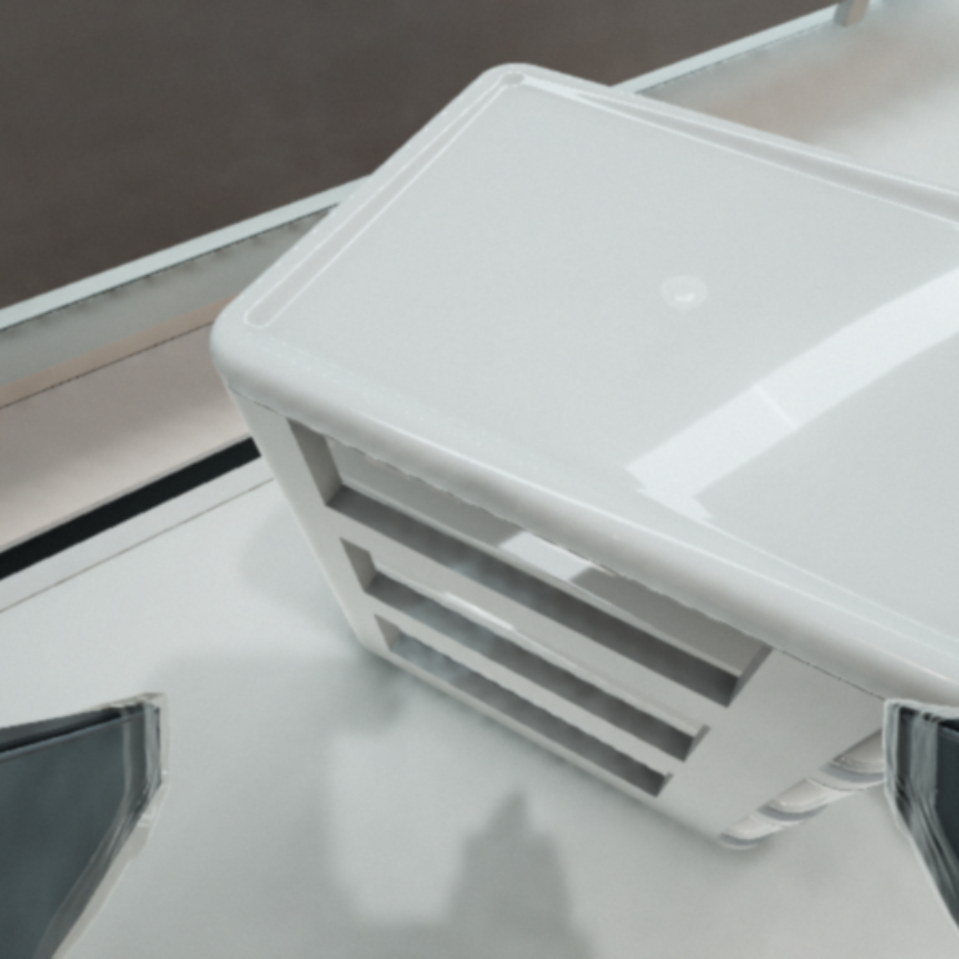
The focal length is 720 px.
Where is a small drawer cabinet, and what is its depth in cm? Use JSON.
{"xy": [876, 423], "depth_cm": 13.9}
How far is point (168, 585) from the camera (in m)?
0.28
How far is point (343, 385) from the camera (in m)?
0.14
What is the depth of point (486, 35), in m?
0.38
